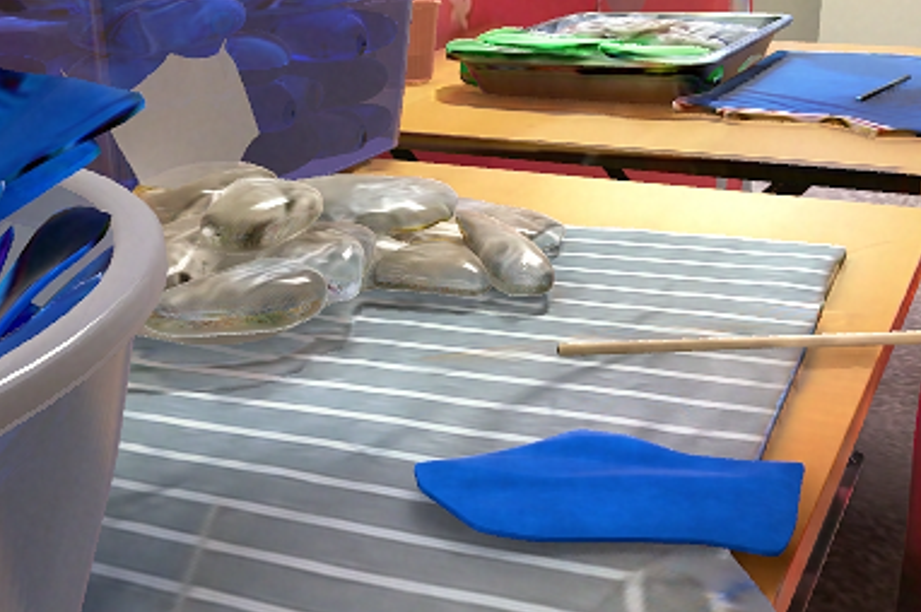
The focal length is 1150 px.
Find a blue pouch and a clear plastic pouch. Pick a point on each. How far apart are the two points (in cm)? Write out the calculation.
Blue pouch: pixel (577, 487), depth: about 30.3 cm
Clear plastic pouch: pixel (273, 307), depth: about 40.2 cm
Difference across the image: about 10.7 cm
Depth difference = 40.2 - 30.3 = 9.9 cm
Straight-line distance = sqrt(difference across the image^2 + depth difference^2) = sqrt(10.7^2 + 9.9^2) = 14.6 cm
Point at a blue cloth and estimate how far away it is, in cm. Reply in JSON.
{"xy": [770, 87], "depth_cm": 105.6}
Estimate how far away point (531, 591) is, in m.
0.273
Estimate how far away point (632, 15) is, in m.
1.328
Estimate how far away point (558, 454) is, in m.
0.324
